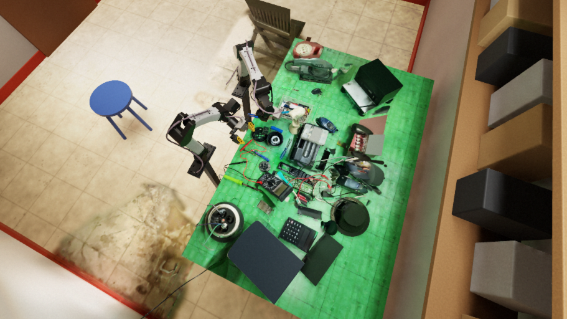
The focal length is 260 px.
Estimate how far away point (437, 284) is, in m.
0.719
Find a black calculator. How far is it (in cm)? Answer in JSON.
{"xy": [300, 230], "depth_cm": 132.9}
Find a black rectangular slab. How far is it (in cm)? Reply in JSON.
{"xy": [312, 265], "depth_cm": 126.6}
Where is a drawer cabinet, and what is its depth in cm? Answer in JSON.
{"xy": [254, 255], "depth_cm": 109.0}
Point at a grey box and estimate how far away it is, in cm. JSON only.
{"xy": [374, 141], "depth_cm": 130.8}
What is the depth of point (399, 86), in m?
1.502
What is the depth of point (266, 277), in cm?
105.5
